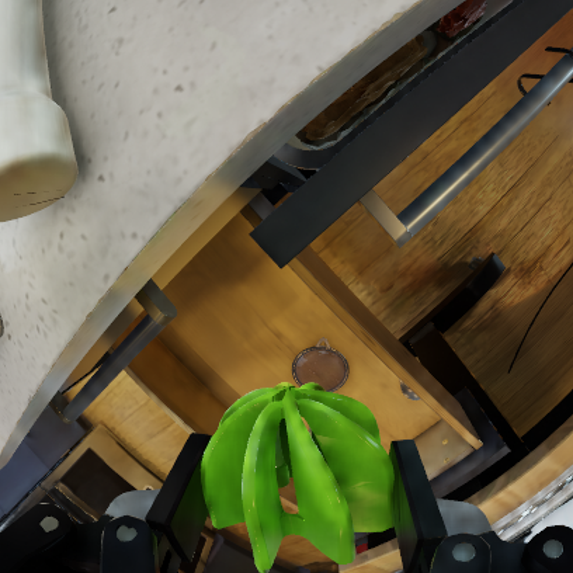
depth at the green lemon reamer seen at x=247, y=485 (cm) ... 6.9
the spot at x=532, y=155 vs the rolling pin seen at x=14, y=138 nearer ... rolling pin seen at x=14, y=138
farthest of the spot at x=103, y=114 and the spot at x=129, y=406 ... spot at x=129, y=406
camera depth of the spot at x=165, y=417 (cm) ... 128.6
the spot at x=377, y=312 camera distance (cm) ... 103.1
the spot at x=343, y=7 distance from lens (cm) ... 6.5
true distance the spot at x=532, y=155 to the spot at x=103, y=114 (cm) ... 120.0
